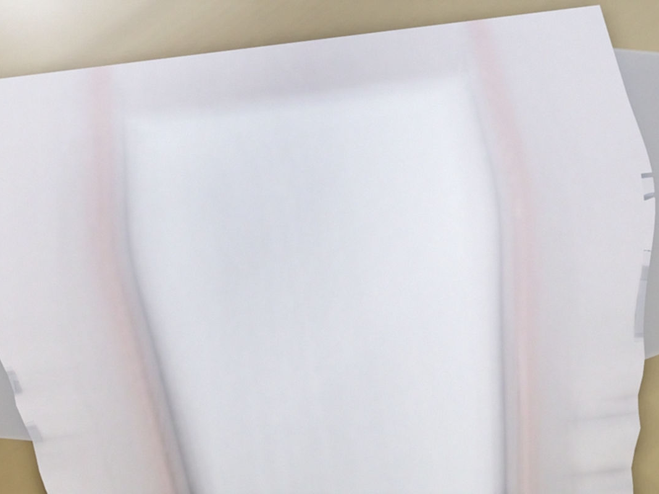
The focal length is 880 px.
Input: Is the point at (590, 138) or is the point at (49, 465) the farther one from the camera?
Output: point at (590, 138)
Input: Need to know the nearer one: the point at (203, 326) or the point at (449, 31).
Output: point at (203, 326)
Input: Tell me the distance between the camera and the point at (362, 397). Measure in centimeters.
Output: 19.5
